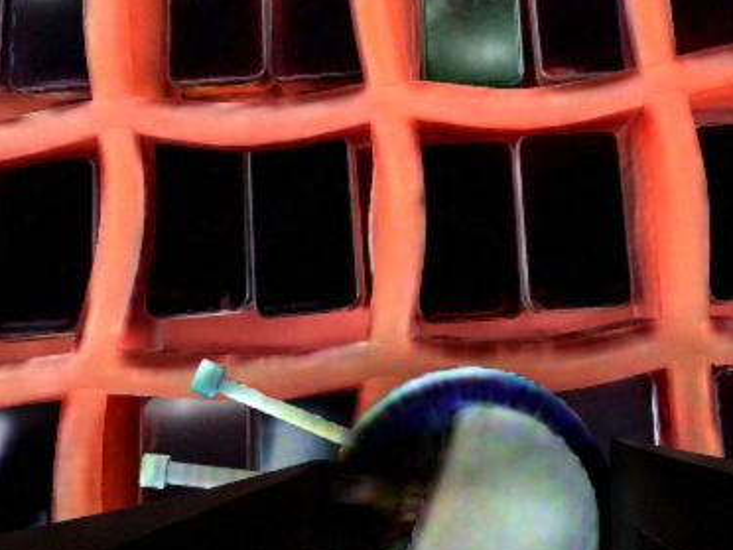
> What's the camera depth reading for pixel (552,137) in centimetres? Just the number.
12.6
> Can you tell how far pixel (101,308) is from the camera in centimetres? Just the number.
13.7
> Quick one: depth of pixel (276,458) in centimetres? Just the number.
13.4
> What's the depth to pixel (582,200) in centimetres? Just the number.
12.4
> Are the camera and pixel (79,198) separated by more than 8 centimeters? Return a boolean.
True
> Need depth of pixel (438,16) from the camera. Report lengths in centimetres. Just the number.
13.4
